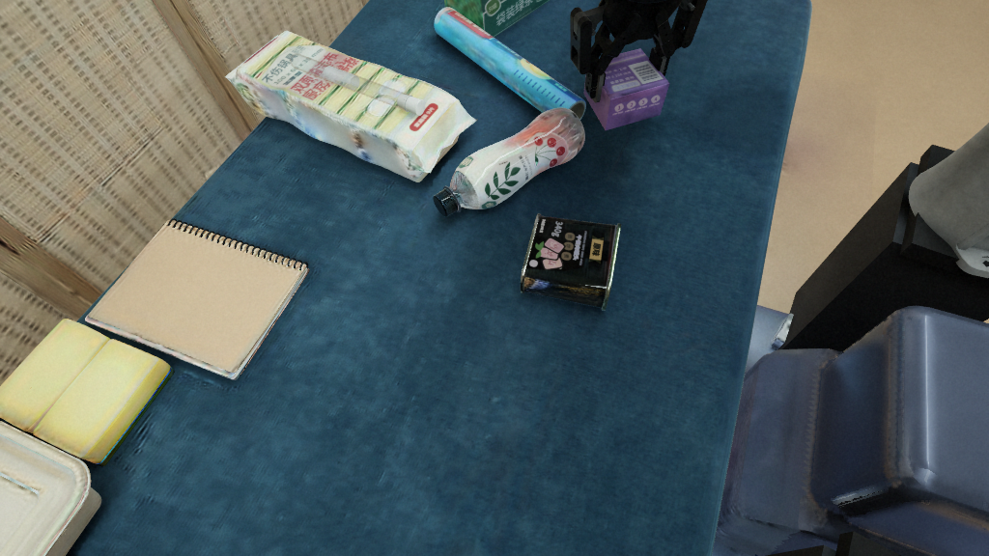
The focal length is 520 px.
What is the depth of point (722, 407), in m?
0.511
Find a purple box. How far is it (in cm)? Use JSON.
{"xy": [629, 98], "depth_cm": 55.8}
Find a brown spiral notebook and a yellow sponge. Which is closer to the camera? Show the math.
Brown spiral notebook: pixel (183, 300), depth ≈ 59.1 cm
Yellow sponge: pixel (123, 367), depth ≈ 53.1 cm
Comparison: 53.1 < 59.1
Answer: yellow sponge
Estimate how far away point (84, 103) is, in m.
0.890
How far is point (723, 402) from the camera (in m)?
0.513
